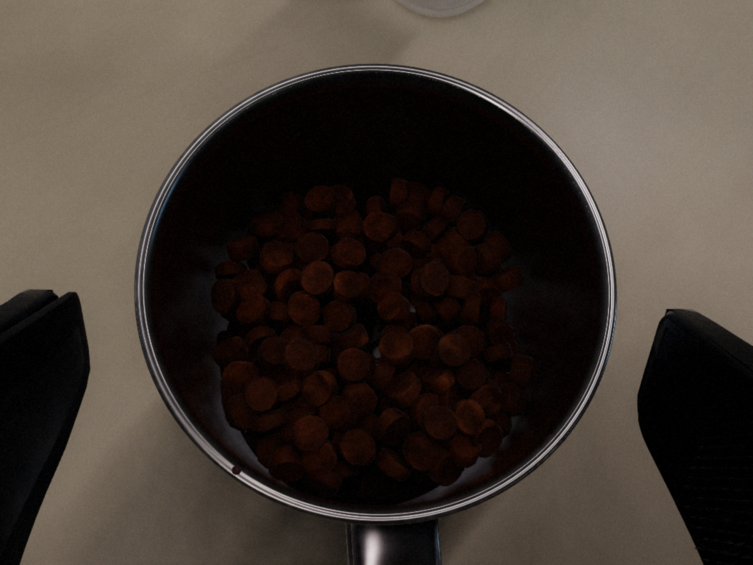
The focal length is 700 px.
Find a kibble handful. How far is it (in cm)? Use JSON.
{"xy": [412, 240], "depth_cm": 15.7}
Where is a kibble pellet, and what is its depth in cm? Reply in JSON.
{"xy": [435, 283], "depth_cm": 15.1}
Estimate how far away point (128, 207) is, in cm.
20.7
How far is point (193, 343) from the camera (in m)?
0.15
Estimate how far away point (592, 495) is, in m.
0.19
